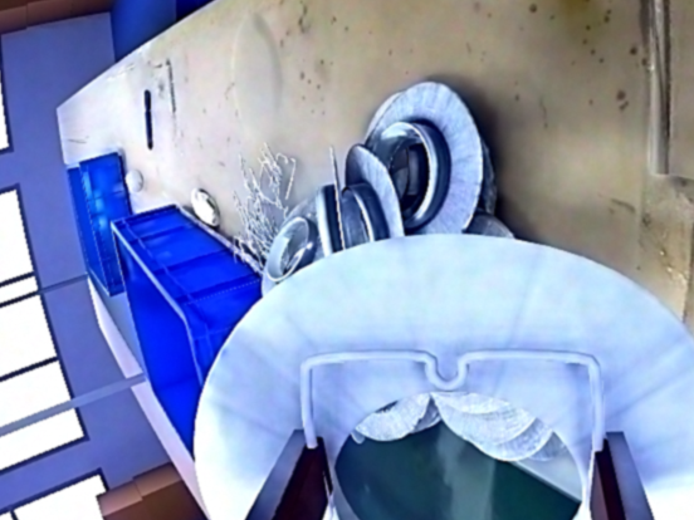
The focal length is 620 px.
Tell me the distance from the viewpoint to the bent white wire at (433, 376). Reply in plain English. The bent white wire at (433, 376) appears at a camera distance of 114 millimeters.
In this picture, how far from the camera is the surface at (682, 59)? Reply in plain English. The estimated depth of the surface at (682, 59) from the camera is 253 millimeters.
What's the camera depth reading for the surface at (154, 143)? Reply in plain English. In this image, the depth of the surface at (154, 143) is roughly 1310 millimeters.
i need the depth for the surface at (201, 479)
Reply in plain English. The camera is separated from the surface at (201, 479) by 145 millimeters.
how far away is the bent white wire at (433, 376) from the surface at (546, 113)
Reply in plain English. The estimated distance from the bent white wire at (433, 376) to the surface at (546, 113) is 284 millimeters.
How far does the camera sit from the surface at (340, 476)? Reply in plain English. In camera coordinates, the surface at (340, 476) has a depth of 824 millimeters.
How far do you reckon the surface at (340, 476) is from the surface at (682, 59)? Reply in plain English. The distance from the surface at (340, 476) to the surface at (682, 59) is 714 millimeters.
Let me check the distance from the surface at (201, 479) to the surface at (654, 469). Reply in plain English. A straight line from the surface at (201, 479) to the surface at (654, 469) would be 107 millimeters long.
